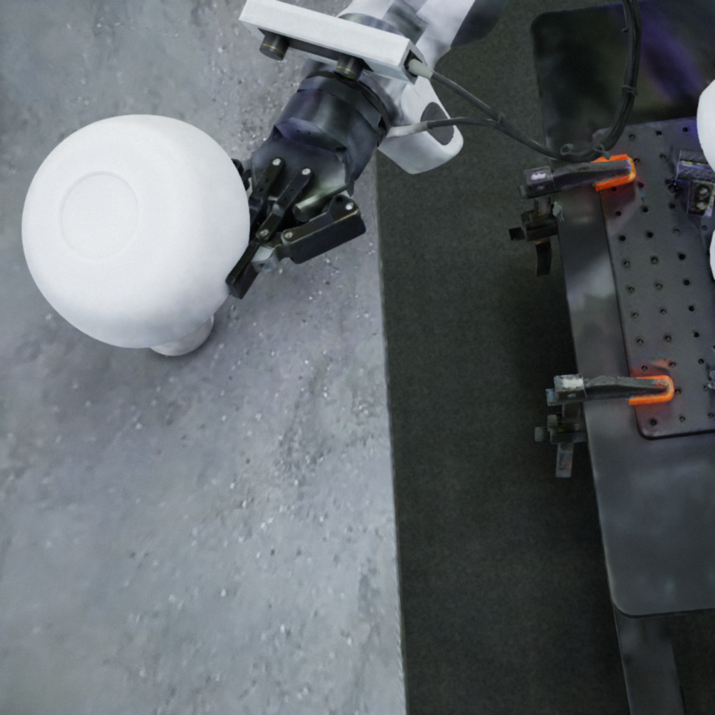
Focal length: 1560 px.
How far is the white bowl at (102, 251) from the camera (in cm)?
111.1
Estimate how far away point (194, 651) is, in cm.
123.1
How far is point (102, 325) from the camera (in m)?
1.095
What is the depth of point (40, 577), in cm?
126.6
